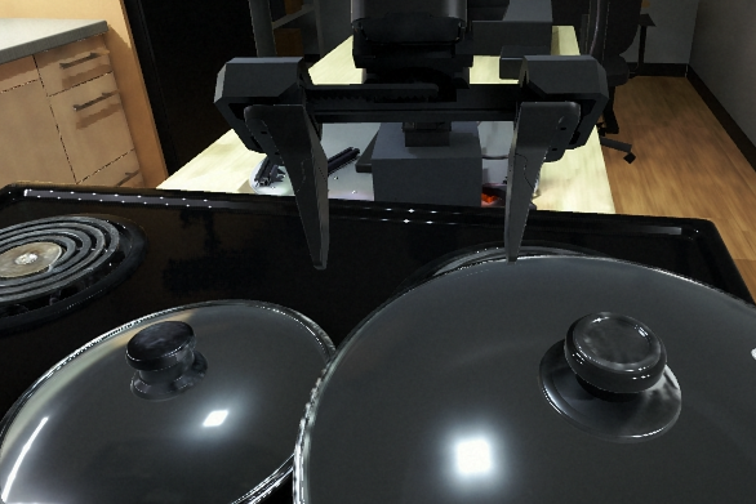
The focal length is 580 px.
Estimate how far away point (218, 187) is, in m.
0.86
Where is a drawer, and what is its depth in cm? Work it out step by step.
Position in the image: (99, 125)
Edge pixels: (80, 84), (107, 164)
Size in pixels = √((107 - 80)² + (164 - 84)²) = 84 px
Physical size ≈ 27.3 cm
Distance from the camera = focal length · physical size / size in pixels = 580 · 27.3 / 84 = 188.5 cm
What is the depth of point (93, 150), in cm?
186.0
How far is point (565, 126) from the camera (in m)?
0.29
